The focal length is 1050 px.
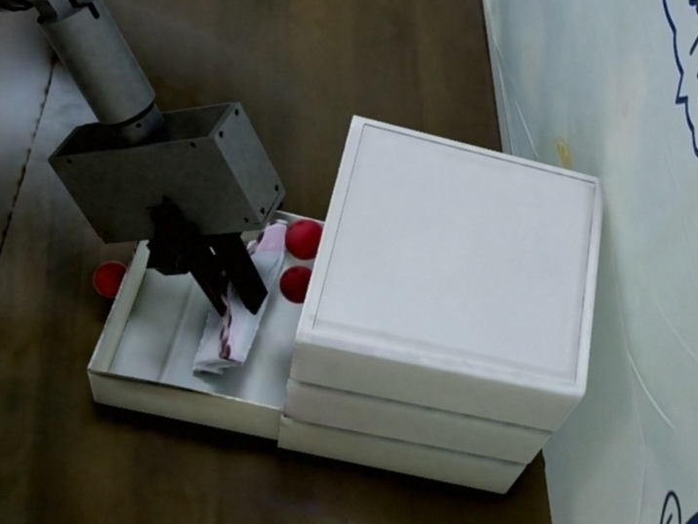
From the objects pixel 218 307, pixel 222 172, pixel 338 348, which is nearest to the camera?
pixel 338 348

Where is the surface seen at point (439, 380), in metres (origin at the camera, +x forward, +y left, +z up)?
(0.698, -0.060, -0.078)

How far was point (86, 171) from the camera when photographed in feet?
2.590

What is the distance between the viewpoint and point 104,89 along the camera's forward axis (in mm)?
729

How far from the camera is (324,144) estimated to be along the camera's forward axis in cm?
102.8

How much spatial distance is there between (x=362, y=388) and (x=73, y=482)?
0.875 feet

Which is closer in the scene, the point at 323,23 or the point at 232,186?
the point at 232,186

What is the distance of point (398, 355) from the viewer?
682 mm

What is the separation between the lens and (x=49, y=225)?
0.958 m

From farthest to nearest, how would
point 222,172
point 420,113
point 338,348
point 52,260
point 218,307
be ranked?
point 420,113, point 52,260, point 218,307, point 222,172, point 338,348

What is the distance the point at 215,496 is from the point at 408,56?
49.3 centimetres

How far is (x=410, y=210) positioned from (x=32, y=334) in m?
0.362

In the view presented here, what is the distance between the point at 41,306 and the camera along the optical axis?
36.24 inches

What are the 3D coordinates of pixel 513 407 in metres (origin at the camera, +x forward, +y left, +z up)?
(0.716, -0.112, -0.100)

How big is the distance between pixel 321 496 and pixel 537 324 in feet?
0.865

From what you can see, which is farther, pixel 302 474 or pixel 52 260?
pixel 52 260

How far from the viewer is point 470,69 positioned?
109.2 cm

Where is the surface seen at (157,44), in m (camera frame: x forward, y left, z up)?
(1.065, 0.189, 0.216)

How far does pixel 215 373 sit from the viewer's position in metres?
0.897

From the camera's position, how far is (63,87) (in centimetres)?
102.9

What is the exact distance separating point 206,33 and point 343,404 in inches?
18.86

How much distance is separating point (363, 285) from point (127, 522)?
0.958 feet
